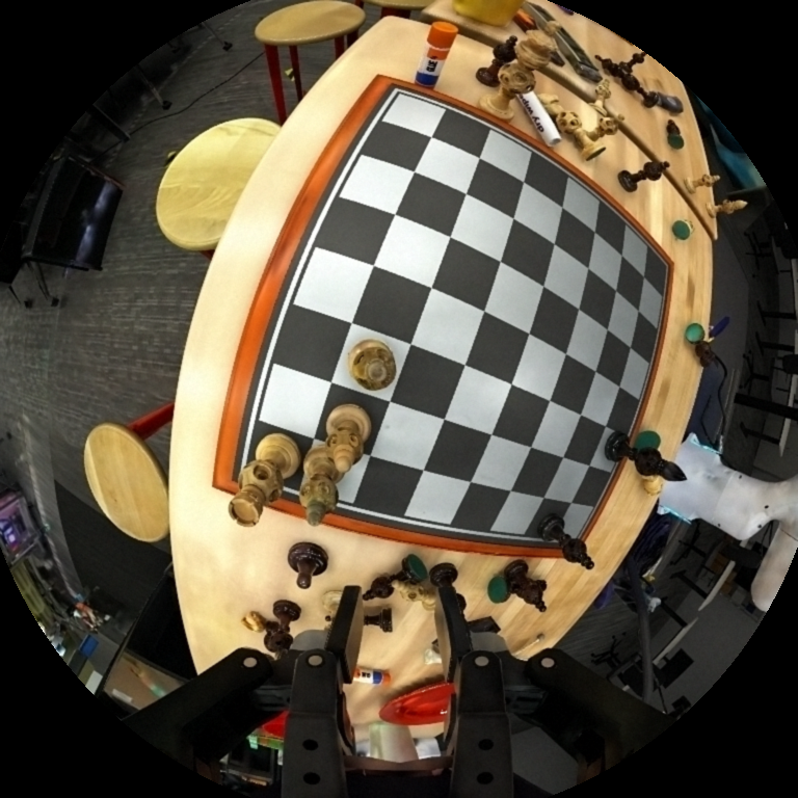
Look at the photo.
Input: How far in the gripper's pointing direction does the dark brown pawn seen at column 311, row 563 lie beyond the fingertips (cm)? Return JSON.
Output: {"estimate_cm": 11}
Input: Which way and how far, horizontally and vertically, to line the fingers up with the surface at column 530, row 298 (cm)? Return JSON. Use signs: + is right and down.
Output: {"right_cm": 10, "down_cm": -16}
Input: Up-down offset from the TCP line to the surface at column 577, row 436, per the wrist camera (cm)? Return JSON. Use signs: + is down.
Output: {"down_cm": -5}
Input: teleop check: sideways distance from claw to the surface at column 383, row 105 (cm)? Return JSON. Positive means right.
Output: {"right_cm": -1}
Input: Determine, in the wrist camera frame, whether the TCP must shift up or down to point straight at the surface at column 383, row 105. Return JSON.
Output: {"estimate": "up"}
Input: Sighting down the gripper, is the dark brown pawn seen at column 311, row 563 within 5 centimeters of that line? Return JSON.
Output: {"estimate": false}
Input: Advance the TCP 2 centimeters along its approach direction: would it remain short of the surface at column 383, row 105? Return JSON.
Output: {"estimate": true}
